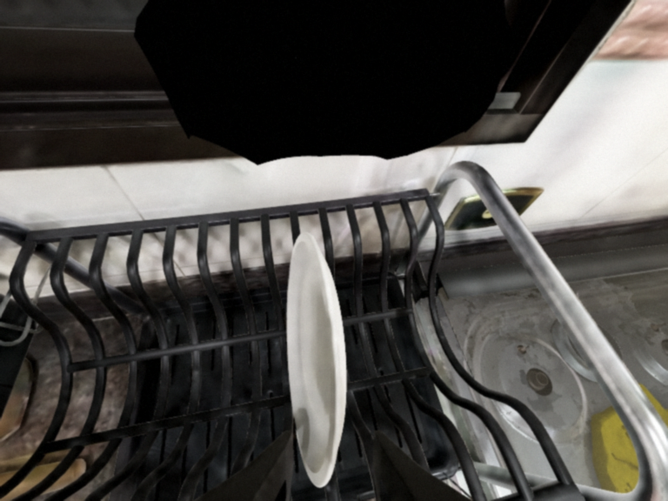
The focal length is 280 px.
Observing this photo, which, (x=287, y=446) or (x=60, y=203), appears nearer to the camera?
(x=287, y=446)

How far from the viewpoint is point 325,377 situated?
6.92 inches

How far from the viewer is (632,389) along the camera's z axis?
0.466 ft

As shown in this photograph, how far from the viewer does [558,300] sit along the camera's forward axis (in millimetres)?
172

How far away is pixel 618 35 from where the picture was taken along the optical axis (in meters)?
0.225

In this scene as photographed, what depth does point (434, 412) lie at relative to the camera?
0.202 metres

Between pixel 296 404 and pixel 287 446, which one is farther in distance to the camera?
pixel 296 404

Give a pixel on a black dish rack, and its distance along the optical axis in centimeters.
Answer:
(190, 409), 24.7 centimeters

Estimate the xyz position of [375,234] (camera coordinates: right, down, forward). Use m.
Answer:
(0.059, -0.023, 0.396)

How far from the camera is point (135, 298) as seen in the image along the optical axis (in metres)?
0.397

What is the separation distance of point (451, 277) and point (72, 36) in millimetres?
450

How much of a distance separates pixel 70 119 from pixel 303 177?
0.181 meters

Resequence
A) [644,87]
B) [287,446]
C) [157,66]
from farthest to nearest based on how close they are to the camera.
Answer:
[644,87], [287,446], [157,66]

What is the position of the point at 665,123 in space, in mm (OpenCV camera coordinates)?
(395, -151, 329)

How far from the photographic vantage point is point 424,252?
46.6cm

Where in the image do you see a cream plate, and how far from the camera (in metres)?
[306, 372], 0.231 metres

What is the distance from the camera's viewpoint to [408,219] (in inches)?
10.66

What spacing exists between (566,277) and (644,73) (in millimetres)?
273
